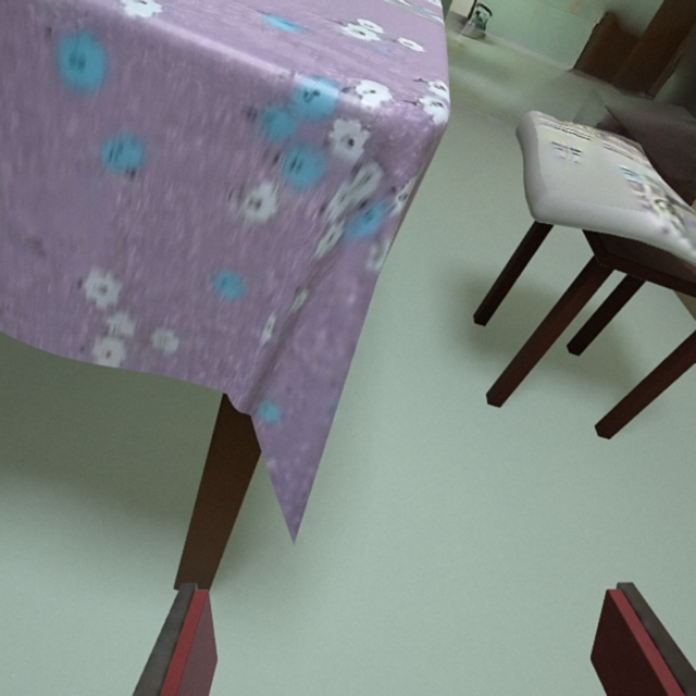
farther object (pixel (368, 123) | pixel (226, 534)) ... pixel (226, 534)
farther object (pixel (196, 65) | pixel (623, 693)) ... pixel (196, 65)
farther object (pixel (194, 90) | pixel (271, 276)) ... pixel (271, 276)
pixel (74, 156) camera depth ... 28.1 cm
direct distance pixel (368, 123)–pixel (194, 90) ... 8.7 cm
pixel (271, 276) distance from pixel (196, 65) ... 11.6 cm
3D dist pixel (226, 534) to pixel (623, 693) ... 57.0 cm
